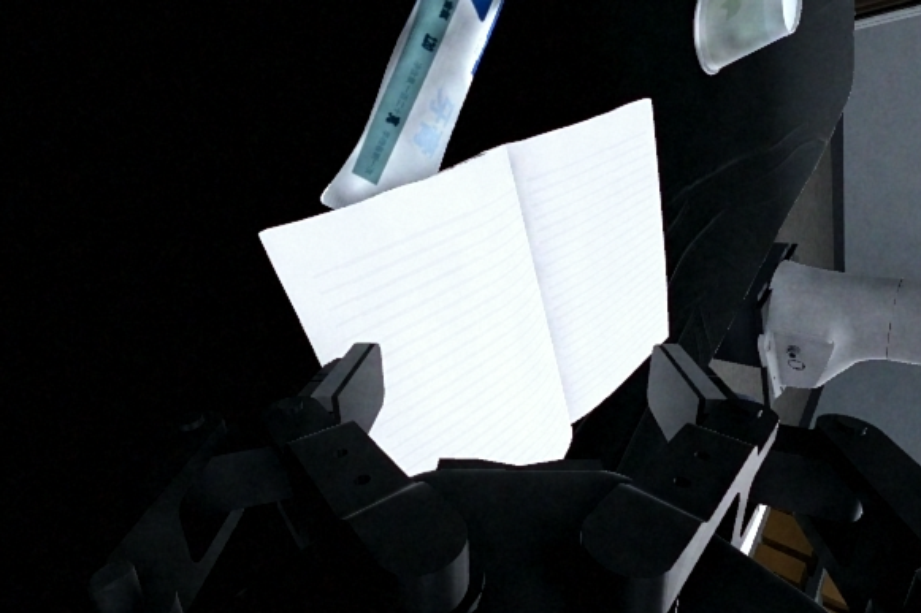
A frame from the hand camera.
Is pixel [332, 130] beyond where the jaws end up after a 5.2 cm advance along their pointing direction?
Yes

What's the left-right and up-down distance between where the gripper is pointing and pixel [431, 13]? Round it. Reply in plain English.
It needs 4 cm left and 12 cm up.

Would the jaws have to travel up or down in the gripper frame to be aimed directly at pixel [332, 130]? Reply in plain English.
You'd move up.

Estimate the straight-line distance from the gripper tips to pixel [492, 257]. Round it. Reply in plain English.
Something like 11 cm.

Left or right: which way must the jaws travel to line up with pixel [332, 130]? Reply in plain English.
From what I can see, left.

